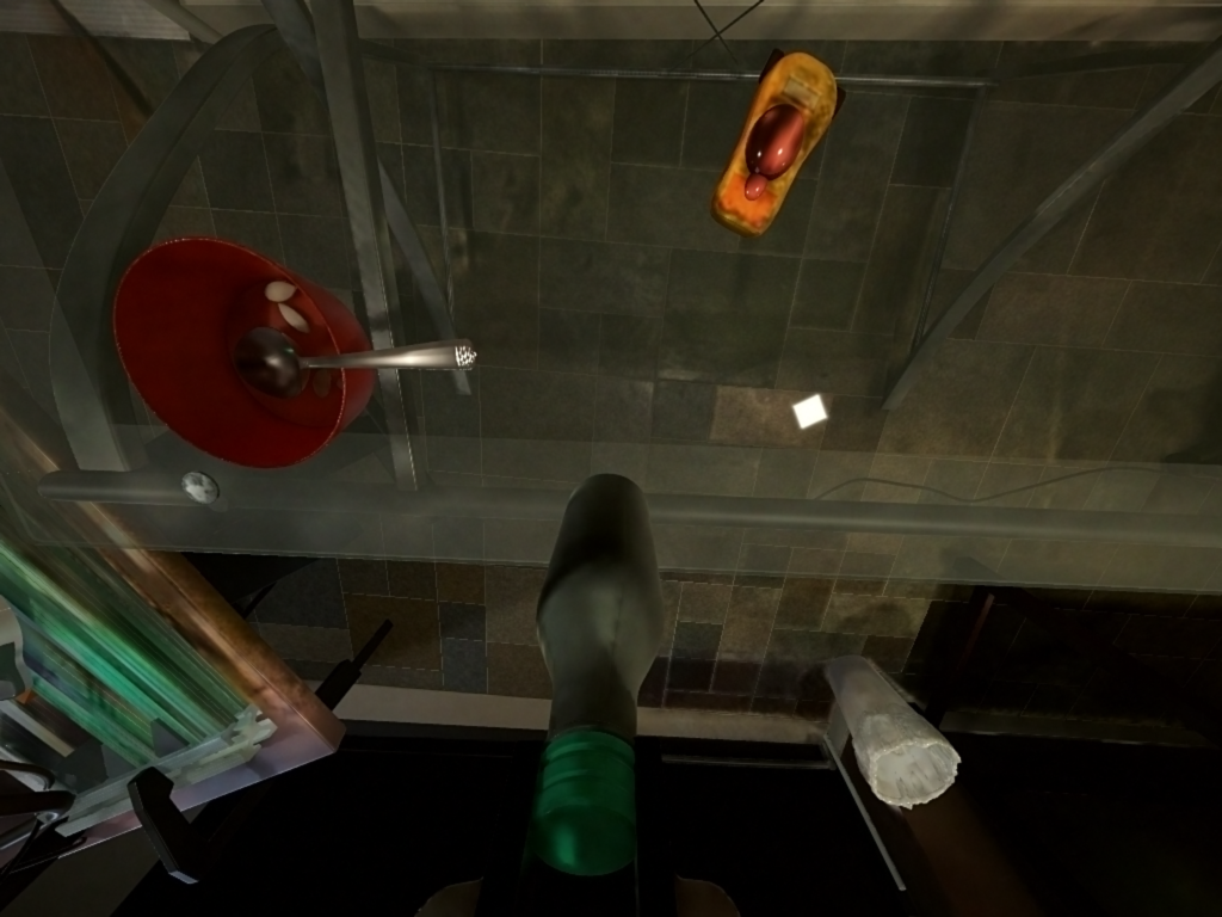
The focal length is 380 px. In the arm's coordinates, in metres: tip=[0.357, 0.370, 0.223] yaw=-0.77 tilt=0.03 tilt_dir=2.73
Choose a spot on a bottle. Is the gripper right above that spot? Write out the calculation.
Bottle: at (580, 611)
Spot straight below the gripper: (608, 515)
Offset right in the image ~ -0.005 m
Offset up in the image ~ 0.023 m, after correcting for the viewing angle (in raw pixels, the point is below the landing spot)
Image right, in the arm's axes = (cos(yaw), sin(yaw)) = (cos(-0.77), sin(-0.77)) = (0.718, -0.696)
Image up, in the arm's axes = (-sin(yaw), cos(yaw)) = (0.696, 0.718)
Move = offset right * image right + offset up * image up = -0.005 * (0.718, -0.696) + 0.023 * (0.696, 0.718) = (0.012, 0.020) m
Target = tip + move = (0.357, 0.370) + (0.012, 0.020) = (0.369, 0.390) m
Distance to move = sqrt(0.012**2 + 0.020**2) = 0.023 m
Lined up (within 0.02 m)? 0.023 >= 0.02, so no
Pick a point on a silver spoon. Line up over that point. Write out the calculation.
Silver spoon: at (264, 370)
Spot straight below the gripper: (608, 515)
Offset right in the image ~ -0.224 m
Offset up in the image ~ 0.085 m
Image right, in the arm's axes = (cos(yaw), sin(yaw)) = (cos(-0.77), sin(-0.77)) = (0.718, -0.696)
Image up, in the arm's axes = (-sin(yaw), cos(yaw)) = (0.696, 0.718)
Move = offset right * image right + offset up * image up = -0.224 * (0.718, -0.696) + 0.085 * (0.696, 0.718) = (-0.102, 0.217) m
Target = tip + move = (0.357, 0.370) + (-0.102, 0.217) = (0.255, 0.587) m
Distance to move = sqrt((-0.102)**2 + 0.217**2) = 0.240 m
Lined up to begin with (within 0.02 m)? 0.240 >= 0.02, so no
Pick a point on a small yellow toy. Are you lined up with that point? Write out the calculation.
Small yellow toy: at (747, 204)
Spot straight below the gripper: (608, 515)
Offset right in the image ~ 0.072 m
Offset up in the image ~ 0.171 m
Image right, in the arm's axes = (cos(yaw), sin(yaw)) = (cos(-0.77), sin(-0.77)) = (0.718, -0.696)
Image up, in the arm's axes = (-sin(yaw), cos(yaw)) = (0.696, 0.718)
Move = offset right * image right + offset up * image up = 0.072 * (0.718, -0.696) + 0.171 * (0.696, 0.718) = (0.171, 0.073) m
Target = tip + move = (0.357, 0.370) + (0.171, 0.073) = (0.528, 0.443) m
Distance to move = sqrt(0.171**2 + 0.073**2) = 0.186 m
Lined up (within 0.02 m)? 0.186 >= 0.02, so no
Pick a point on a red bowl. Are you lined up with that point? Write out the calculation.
Red bowl: at (199, 295)
Spot straight below the gripper: (608, 515)
Offset right in the image ~ -0.235 m
Offset up in the image ~ 0.129 m
Image right, in the arm's axes = (cos(yaw), sin(yaw)) = (cos(-0.77), sin(-0.77)) = (0.718, -0.696)
Image up, in the arm's axes = (-sin(yaw), cos(yaw)) = (0.696, 0.718)
Move = offset right * image right + offset up * image up = -0.235 * (0.718, -0.696) + 0.129 * (0.696, 0.718) = (-0.079, 0.256) m
Target = tip + move = (0.357, 0.370) + (-0.079, 0.256) = (0.278, 0.626) m
Distance to move = sqrt((-0.079)**2 + 0.256**2) = 0.268 m
Lined up (within 0.02 m)? 0.268 >= 0.02, so no
